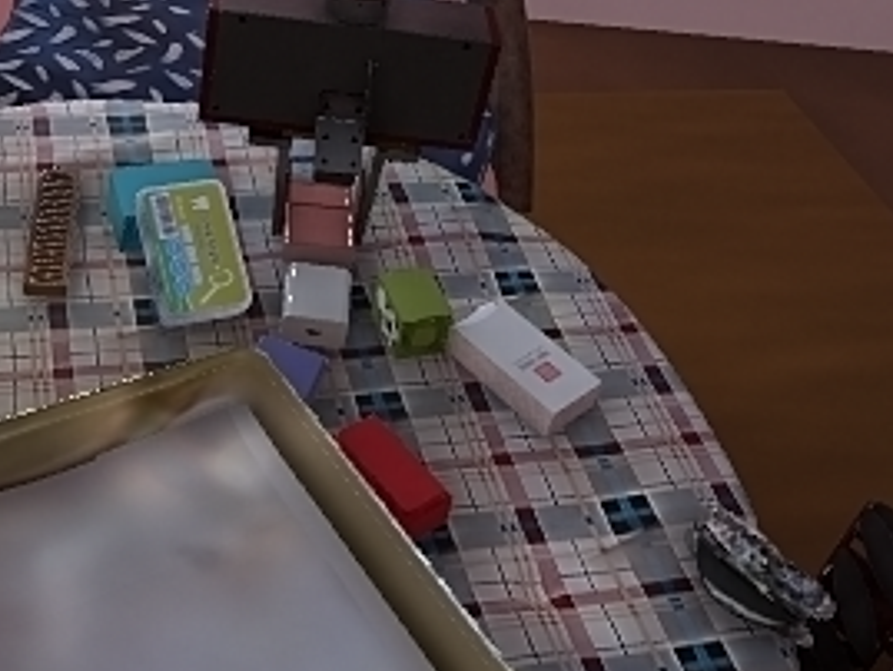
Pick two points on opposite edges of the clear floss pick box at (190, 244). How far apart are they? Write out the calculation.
Physical size ≈ 8.4 cm
Opposite edges: (176, 183), (208, 321)
Size in pixels = √((208 − 176)² + (321 − 183)²) = 142 px
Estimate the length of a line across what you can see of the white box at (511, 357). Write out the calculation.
Physical size ≈ 8.3 cm
Opposite edges: (465, 319), (580, 414)
Size in pixels = √((580 − 465)² + (414 − 319)²) = 149 px
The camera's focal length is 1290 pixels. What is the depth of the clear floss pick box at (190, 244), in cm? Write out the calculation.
Depth = focal length × physical size ÷ size in pixels = 1290 × 8.4 ÷ 142 = 76.3 cm
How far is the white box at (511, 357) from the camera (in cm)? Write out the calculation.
Depth = focal length × physical size ÷ size in pixels = 1290 × 8.3 ÷ 149 = 71.9 cm
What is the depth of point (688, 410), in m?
0.732
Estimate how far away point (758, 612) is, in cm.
60.6
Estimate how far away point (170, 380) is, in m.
0.633
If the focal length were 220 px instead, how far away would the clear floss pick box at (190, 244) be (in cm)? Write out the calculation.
Depth = focal length × physical size ÷ size in pixels = 220 × 8.4 ÷ 142 = 13.0 cm
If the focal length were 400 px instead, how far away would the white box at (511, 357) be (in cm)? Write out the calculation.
Depth = focal length × physical size ÷ size in pixels = 400 × 8.3 ÷ 149 = 22.3 cm
